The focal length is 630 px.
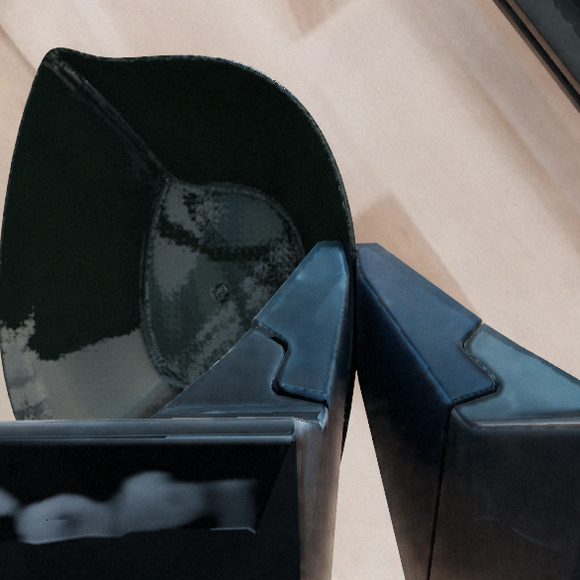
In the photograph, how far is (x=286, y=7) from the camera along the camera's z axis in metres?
0.193

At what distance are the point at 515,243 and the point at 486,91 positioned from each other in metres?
0.044

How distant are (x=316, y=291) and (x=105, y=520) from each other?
0.050 m

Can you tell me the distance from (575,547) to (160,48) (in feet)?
0.664

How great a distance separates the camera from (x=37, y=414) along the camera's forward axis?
0.140 m

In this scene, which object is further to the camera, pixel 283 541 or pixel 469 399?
pixel 469 399

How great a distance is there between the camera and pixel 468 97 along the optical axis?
0.178m

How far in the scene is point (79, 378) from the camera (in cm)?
14.5

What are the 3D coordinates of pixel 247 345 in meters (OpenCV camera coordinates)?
(-0.005, 0.006, 0.070)

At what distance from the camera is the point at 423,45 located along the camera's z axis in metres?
0.181

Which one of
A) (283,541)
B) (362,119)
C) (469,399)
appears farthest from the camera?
(362,119)

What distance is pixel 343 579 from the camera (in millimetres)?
199

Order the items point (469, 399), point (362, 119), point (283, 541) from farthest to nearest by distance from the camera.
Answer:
point (362, 119) → point (469, 399) → point (283, 541)

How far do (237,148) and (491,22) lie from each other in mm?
96

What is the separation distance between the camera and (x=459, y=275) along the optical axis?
182 mm

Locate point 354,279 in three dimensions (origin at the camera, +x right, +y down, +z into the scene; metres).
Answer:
(0.010, -0.002, 0.098)

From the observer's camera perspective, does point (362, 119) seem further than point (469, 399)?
Yes

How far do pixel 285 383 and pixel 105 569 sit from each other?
2.5 centimetres

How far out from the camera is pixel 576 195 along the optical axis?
171mm

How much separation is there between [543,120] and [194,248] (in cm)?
10.4

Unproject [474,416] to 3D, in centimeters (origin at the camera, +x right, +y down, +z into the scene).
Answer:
(1.6, 1.1, 5.5)

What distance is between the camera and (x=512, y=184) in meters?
0.176
